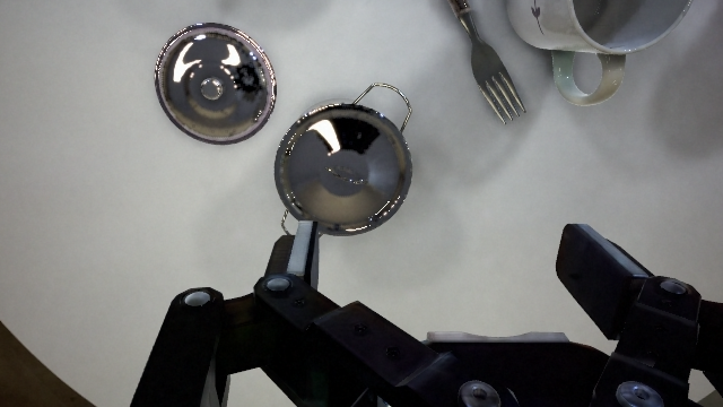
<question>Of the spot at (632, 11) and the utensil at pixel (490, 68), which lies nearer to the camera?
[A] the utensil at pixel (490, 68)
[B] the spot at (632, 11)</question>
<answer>B</answer>
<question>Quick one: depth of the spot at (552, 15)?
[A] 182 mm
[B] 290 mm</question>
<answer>B</answer>
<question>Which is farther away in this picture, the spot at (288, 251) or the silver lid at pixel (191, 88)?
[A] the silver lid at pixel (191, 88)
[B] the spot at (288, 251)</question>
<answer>A</answer>
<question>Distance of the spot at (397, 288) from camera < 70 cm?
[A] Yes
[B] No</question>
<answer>A</answer>
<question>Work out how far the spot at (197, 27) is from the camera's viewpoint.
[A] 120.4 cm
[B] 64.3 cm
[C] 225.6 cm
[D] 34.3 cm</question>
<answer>D</answer>
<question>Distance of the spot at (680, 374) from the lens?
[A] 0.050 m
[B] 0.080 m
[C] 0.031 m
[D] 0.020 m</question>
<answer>B</answer>
